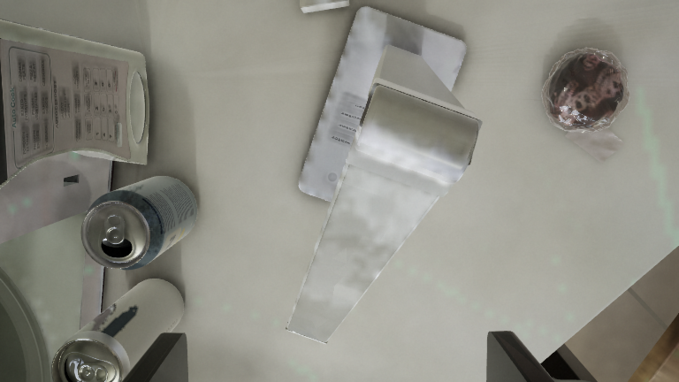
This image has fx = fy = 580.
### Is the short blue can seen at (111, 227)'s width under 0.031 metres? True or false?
False.

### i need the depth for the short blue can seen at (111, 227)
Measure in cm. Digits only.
45

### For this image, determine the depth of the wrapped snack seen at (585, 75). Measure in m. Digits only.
0.50

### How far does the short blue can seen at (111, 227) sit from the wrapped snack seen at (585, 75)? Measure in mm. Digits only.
411

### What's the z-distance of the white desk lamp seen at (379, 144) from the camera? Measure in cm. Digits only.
17

